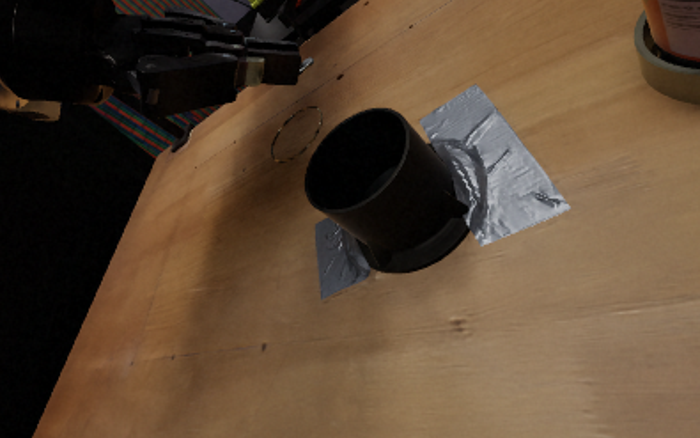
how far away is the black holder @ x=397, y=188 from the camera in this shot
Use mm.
About 215 mm
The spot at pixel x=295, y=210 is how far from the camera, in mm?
About 358 mm
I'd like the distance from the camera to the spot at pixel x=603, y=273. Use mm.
About 203 mm
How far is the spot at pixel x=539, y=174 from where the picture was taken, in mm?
About 240 mm
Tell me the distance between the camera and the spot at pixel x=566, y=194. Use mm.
About 228 mm
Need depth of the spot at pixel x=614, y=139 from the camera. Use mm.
About 227 mm
